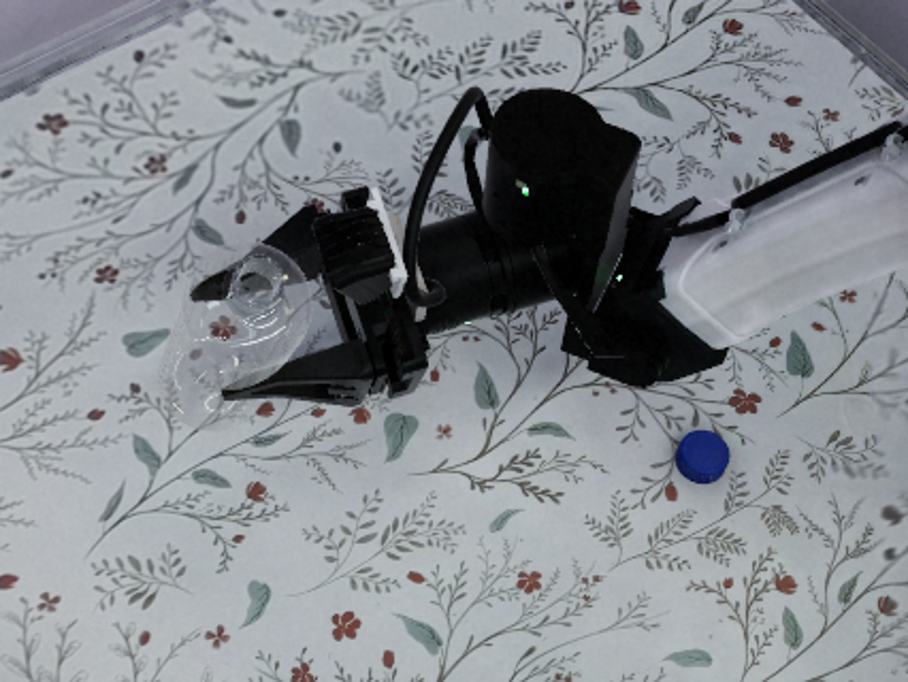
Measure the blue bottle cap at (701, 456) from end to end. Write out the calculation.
True span ≈ 3.1 cm
Edges: (690, 480), (714, 432)
Span in the image = √((714 - 690)² + (480 - 432)²) = 54 px
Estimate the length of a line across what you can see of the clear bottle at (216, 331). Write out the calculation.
True span ≈ 6.2 cm
Edges: (175, 317), (289, 356)
Span in the image = √((289 - 175)² + (356 - 317)²) = 120 px
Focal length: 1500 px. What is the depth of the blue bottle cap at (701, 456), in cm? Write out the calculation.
Distance from the camera = focal length · true span / span in the image = 1500 · 3.1 / 54 = 86.1 cm
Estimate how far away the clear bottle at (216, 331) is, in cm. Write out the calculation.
Distance from the camera = focal length · true span / span in the image = 1500 · 6.2 / 120 = 77.5 cm
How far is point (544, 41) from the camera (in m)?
1.044
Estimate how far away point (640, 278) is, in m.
0.759
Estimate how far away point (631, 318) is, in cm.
76.5
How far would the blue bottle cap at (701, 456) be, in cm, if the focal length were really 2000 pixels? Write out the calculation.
Distance from the camera = focal length · true span / span in the image = 2000 · 3.1 / 54 = 114.8 cm
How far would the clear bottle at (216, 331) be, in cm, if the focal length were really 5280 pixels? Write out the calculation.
Distance from the camera = focal length · true span / span in the image = 5280 · 6.2 / 120 = 272.8 cm
